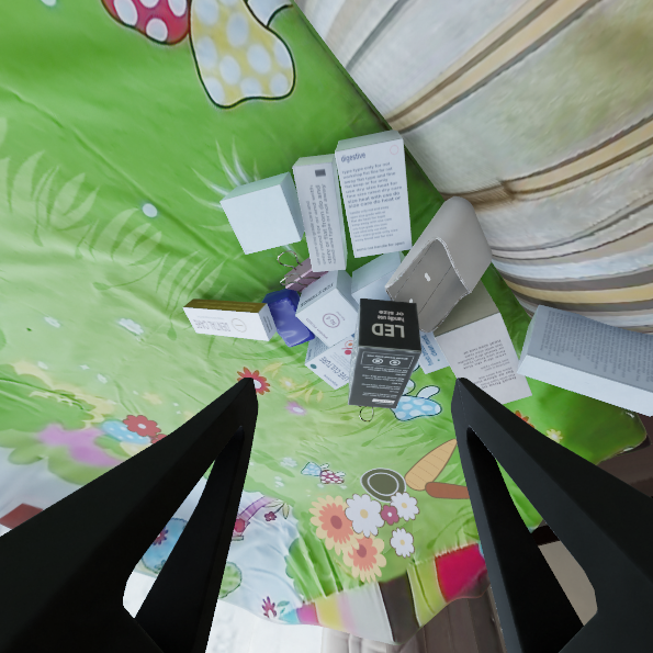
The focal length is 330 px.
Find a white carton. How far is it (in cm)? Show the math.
Pixel: (384, 204)
Opposite edges: (367, 135), (385, 253)
Size in the image = sqrt((385 - 367)**2 + (253 - 135)**2) = 119 px
Physical size ~ 7.2 cm
Distance = focal length * physical size / size in the image = 330 * 7.2 / 119 = 20.0 cm
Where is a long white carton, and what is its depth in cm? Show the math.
Pixel: (319, 226)
Opposite edges: (313, 156), (327, 271)
Size in the image = sqrt((327 - 313)**2 + (271 - 156)**2) = 116 px
Physical size ~ 7.6 cm
Distance = focal length * physical size / size in the image = 330 * 7.6 / 116 = 21.6 cm
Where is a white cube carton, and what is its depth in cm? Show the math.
Pixel: (268, 209)
Opposite edges: (254, 182), (273, 247)
Size in the image = sqrt((273 - 254)**2 + (247 - 182)**2) = 68 px
Physical size ~ 4.5 cm
Distance = focal length * physical size / size in the image = 330 * 4.5 / 68 = 21.8 cm
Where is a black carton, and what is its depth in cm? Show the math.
Pixel: (380, 333)
Opposite edges: (352, 351), (419, 357)
Size in the image = sqrt((419 - 352)**2 + (357 - 351)**2) = 67 px
Physical size ~ 4.4 cm
Distance = focal length * physical size / size in the image = 330 * 4.4 / 67 = 21.7 cm
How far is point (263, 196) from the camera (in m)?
0.205
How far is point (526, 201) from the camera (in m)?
0.182
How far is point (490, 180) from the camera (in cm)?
18.2
